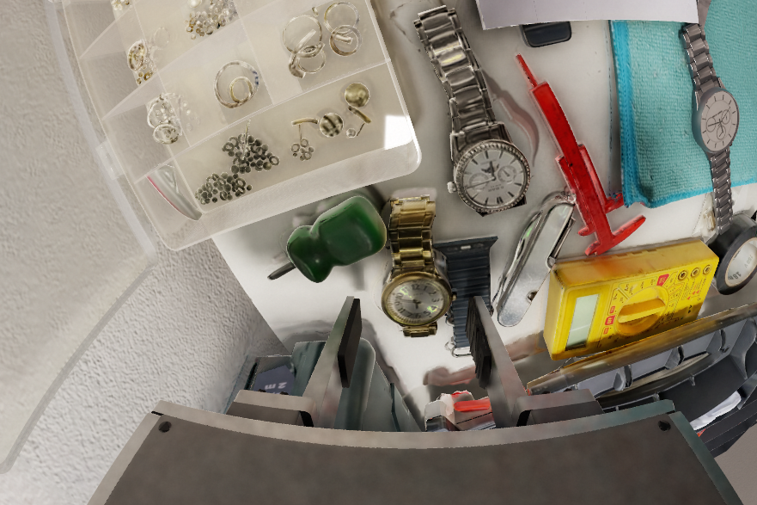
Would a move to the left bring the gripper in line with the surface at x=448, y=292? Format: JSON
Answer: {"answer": false}
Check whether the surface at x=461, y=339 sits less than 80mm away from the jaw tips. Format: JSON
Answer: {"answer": true}
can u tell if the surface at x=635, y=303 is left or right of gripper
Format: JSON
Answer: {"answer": "right"}
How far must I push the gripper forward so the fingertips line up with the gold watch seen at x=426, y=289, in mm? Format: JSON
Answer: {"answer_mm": 14}
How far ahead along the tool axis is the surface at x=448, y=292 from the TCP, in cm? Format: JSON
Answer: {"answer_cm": 1.4}
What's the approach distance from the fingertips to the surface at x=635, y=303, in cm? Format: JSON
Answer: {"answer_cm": 0.9}
